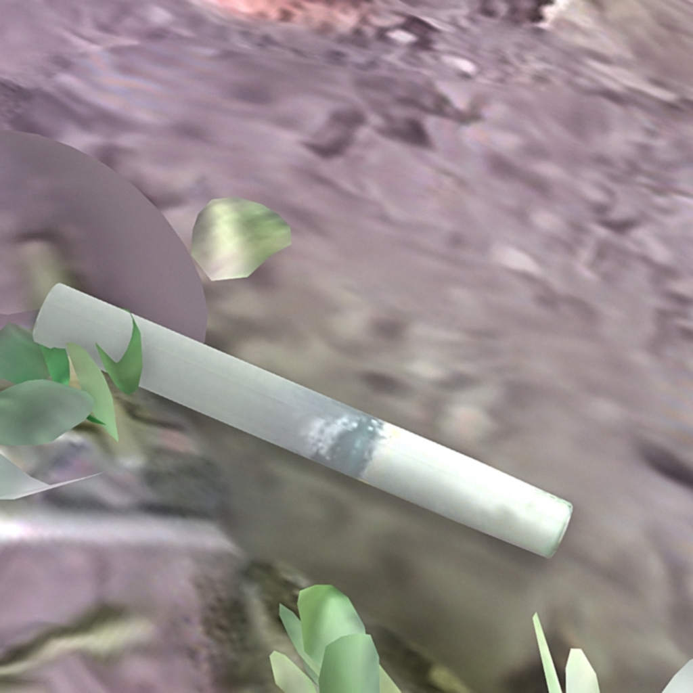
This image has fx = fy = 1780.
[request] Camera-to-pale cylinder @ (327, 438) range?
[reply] 0.40 m
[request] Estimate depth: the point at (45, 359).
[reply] 0.41 m
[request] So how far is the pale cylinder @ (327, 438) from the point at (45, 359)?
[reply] 0.07 m
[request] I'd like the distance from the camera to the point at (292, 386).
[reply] 0.41 m
